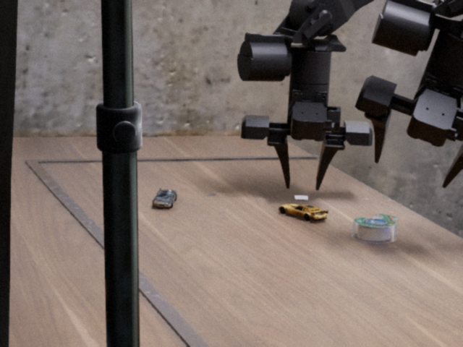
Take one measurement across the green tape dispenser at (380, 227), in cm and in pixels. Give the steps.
Physical size ~ 5.9 cm
Endpoints: (353, 226), (398, 229)
Apparent size = sqrt((398 - 353)**2 + (229 - 226)**2) = 45 px
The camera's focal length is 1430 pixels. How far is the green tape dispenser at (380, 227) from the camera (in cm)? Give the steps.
Distance = focal length * physical size / apparent size = 1430 * 5.9 / 45 = 187.5 cm
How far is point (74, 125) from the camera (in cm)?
249.4
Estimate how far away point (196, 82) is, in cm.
254.1
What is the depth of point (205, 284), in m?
1.595
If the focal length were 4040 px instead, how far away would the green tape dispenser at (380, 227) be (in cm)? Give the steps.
Distance = focal length * physical size / apparent size = 4040 * 5.9 / 45 = 529.7 cm
